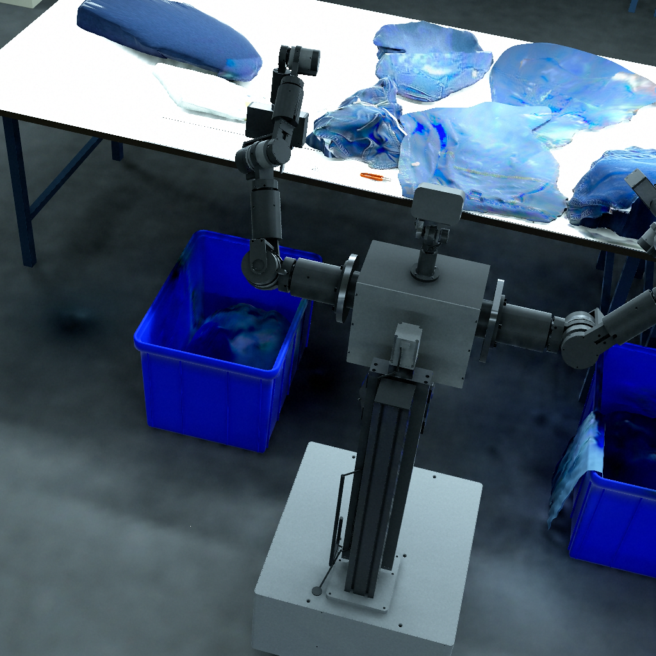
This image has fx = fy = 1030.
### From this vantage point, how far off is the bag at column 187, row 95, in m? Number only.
3.56

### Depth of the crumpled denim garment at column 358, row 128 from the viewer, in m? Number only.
3.38

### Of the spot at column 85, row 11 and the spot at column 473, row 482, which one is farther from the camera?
spot at column 85, row 11

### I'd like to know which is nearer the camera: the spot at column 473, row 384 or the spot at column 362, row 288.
spot at column 362, row 288

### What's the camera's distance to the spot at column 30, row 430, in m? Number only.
3.53

